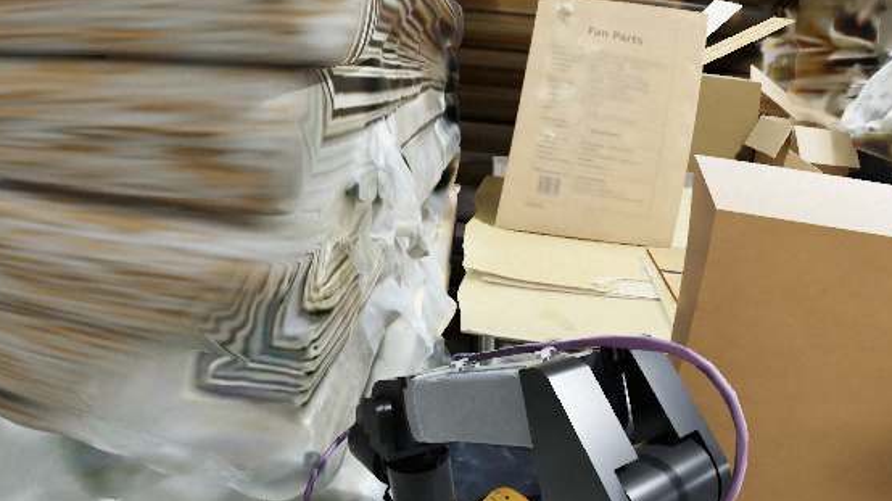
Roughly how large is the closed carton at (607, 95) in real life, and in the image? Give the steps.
Actual size: about 52.0 cm
Opposite edges: (583, 239), (623, 3)
Apparent size = sqrt((623 - 583)^2 + (239 - 3)^2) = 239 px
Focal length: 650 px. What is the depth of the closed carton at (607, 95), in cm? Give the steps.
Depth = focal length * actual size / apparent size = 650 * 52.0 / 239 = 141.4 cm
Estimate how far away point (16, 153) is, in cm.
64.4
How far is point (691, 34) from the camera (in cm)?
128.6
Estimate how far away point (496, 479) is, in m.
0.893
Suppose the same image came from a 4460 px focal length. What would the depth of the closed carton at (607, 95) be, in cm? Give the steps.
Depth = focal length * actual size / apparent size = 4460 * 52.0 / 239 = 970.4 cm
